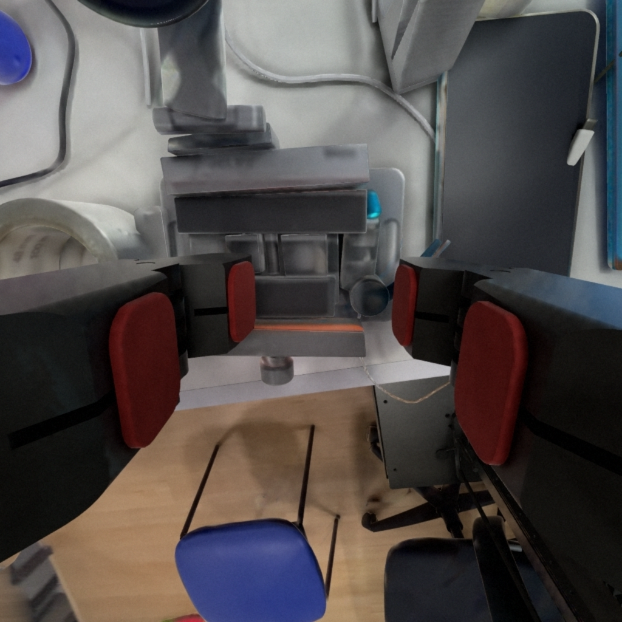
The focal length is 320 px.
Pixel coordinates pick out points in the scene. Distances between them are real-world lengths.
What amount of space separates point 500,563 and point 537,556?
0.233 metres

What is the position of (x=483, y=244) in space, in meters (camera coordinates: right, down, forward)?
(0.110, -0.042, 0.205)

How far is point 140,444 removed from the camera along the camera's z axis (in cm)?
7.1

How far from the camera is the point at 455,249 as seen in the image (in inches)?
8.16

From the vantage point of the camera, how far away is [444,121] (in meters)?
0.192

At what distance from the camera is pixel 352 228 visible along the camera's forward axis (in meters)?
0.164

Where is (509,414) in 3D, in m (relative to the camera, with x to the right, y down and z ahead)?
(0.039, 0.020, 0.063)

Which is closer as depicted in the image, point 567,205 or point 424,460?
point 567,205

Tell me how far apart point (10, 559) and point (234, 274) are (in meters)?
1.311

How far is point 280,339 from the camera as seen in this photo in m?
0.172

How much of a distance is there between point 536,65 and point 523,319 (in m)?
0.205

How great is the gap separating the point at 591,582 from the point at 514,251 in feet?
1.867

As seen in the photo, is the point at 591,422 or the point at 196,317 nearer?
the point at 591,422

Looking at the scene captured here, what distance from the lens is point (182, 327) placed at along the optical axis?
0.115m

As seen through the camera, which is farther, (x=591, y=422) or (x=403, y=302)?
(x=403, y=302)

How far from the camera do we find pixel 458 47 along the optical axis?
16.8 centimetres

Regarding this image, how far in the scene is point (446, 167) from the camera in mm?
197
